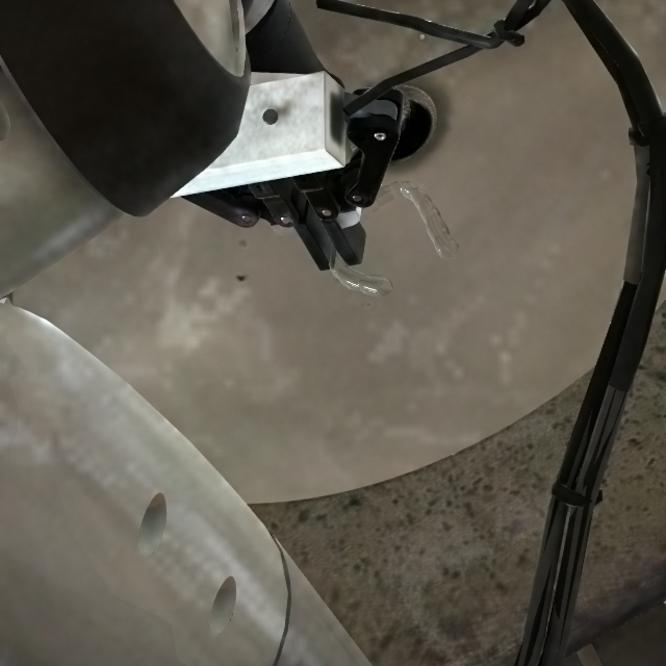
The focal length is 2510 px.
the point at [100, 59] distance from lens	56 centimeters
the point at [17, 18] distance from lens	55 centimeters
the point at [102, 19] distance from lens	55 centimeters
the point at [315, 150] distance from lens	104 centimeters
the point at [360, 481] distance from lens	127 centimeters
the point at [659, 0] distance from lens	133 centimeters
